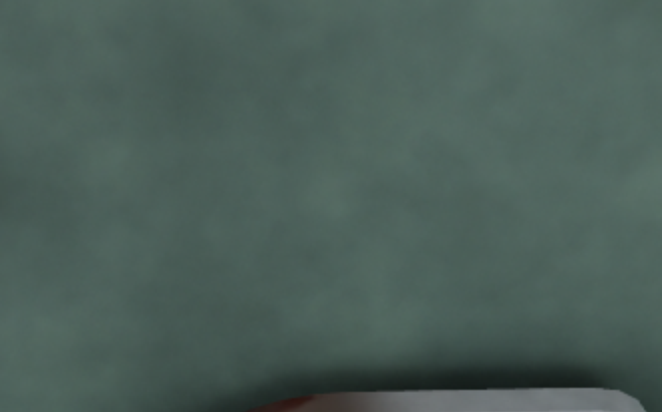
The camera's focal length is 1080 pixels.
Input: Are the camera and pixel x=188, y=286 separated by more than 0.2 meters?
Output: No.
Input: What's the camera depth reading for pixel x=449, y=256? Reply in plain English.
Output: 0.102 meters from the camera.
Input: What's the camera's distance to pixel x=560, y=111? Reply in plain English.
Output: That's 0.095 meters.
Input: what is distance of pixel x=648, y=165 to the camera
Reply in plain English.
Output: Somewhere near 0.098 meters.
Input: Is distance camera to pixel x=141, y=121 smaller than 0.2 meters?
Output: Yes.
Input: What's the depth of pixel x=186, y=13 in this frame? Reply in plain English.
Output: The depth is 0.091 meters.
